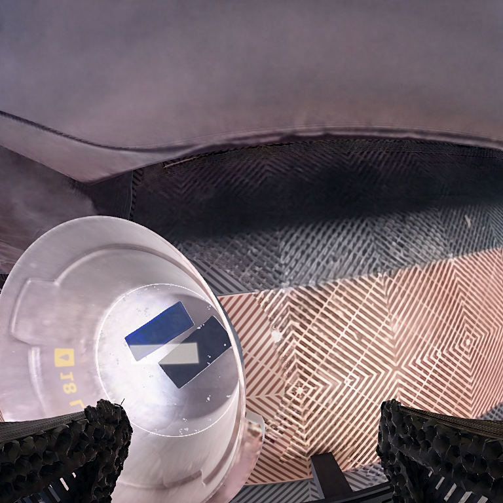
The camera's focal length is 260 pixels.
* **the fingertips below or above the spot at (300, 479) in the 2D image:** Above
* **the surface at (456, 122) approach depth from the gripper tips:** 167 millimetres
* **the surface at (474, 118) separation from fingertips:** 384 millimetres
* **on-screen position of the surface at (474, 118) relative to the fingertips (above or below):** Above
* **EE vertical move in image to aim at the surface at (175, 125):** Up
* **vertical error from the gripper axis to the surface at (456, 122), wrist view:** Up: 209 millimetres
